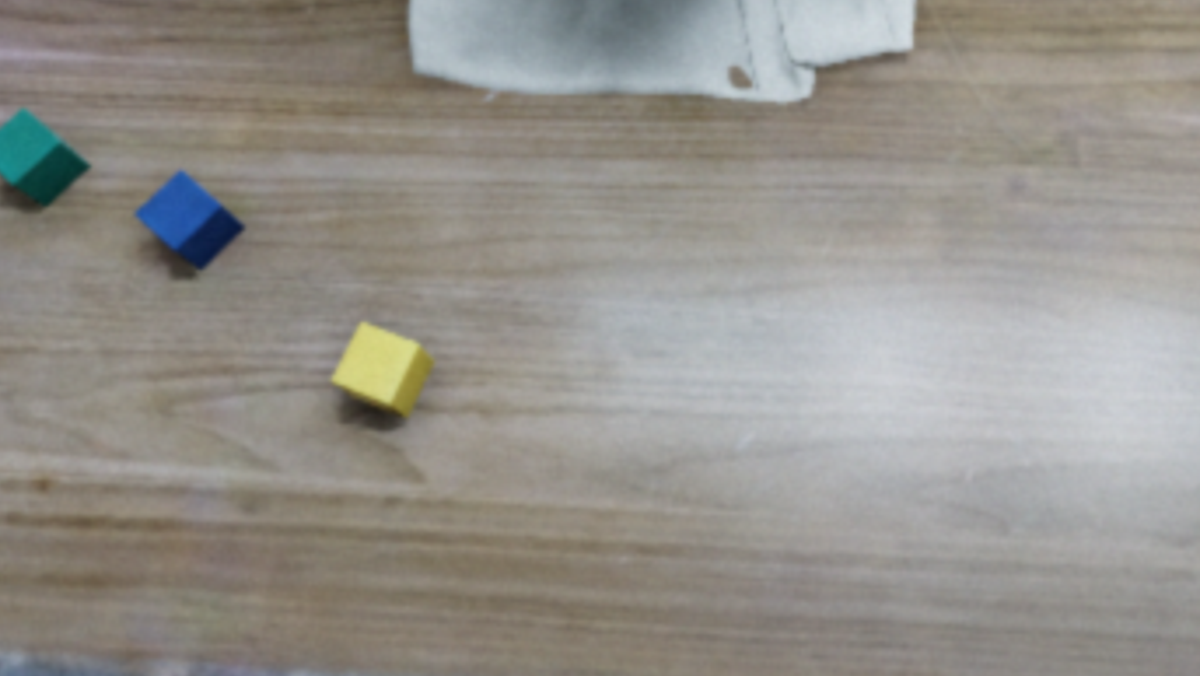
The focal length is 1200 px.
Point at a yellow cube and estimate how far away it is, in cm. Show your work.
Position in the image: (393, 369)
Edges: (346, 352), (423, 388)
Size in the image = sqrt((423 - 346)^2 + (388 - 352)^2) = 85 px
True size ≈ 3.2 cm
Depth = focal length * true size / size in the image = 1200 * 3.2 / 85 = 45.2 cm
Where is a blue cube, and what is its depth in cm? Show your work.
Position in the image: (183, 208)
Edges: (159, 189), (221, 251)
Size in the image = sqrt((221 - 159)^2 + (251 - 189)^2) = 88 px
True size ≈ 3.4 cm
Depth = focal length * true size / size in the image = 1200 * 3.4 / 88 = 46.4 cm
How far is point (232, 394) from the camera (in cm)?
47.0
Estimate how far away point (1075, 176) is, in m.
0.485
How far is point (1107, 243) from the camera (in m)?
0.474
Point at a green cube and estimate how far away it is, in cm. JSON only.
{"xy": [26, 148], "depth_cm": 48.5}
